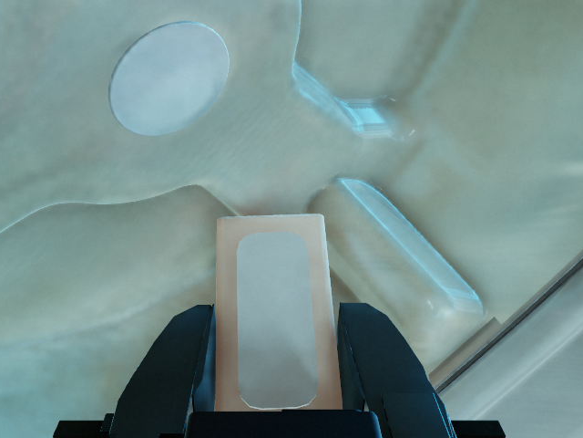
**Estimate how far from the lens the surface at (x=334, y=238) is. Answer in m.**
0.184m or so.

**how far away is the surface at (x=7, y=401) from the camera in this shot
Answer in m.**
Depth: 0.157m.

**Looking at this photo, what's the depth of the surface at (x=153, y=395)? Answer in m.**
I'd estimate 0.113m.

**Is the surface at (x=421, y=4) farther from the camera than the surface at (x=259, y=362), or is it the other way around?**
The more distant is the surface at (x=421, y=4).

**From the camera's viewpoint, is the surface at (x=83, y=232) closer in than the surface at (x=151, y=126)?**
No

**Checking: how far is the surface at (x=421, y=4) from the surface at (x=7, y=401)? Answer in m.**
About 0.181m, straight-line.

